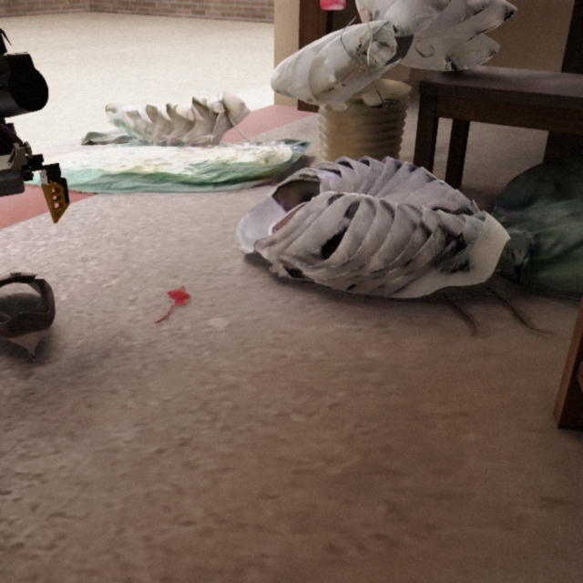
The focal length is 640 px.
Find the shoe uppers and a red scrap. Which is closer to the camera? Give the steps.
Shoe uppers: pixel (381, 35), depth ≈ 123.1 cm
Red scrap: pixel (179, 293), depth ≈ 107.8 cm
Depths: 107.8 < 123.1
Closer: red scrap
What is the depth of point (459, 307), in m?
1.06
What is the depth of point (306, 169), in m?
1.27
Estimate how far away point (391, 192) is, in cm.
118.0
